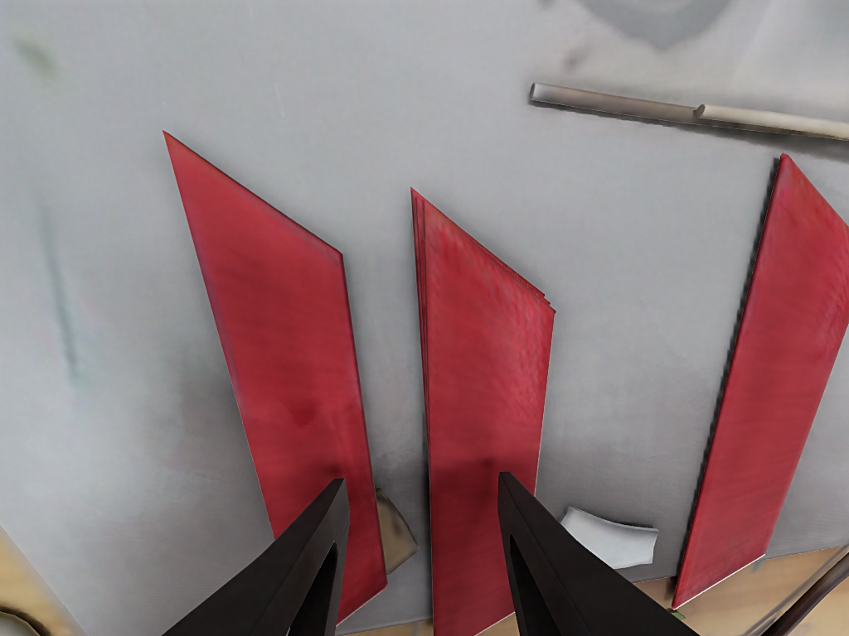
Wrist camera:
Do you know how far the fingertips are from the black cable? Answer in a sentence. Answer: I'd put it at 0.191 meters.
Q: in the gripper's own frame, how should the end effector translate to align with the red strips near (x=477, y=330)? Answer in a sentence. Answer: The offset is 0.014 meters to the right and 0.045 meters up.
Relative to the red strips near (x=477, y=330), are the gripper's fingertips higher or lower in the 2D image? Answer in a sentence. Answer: In the 2D image, the gripper's fingertips appear lower than the red strips near (x=477, y=330).
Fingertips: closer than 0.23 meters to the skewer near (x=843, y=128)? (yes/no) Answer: yes
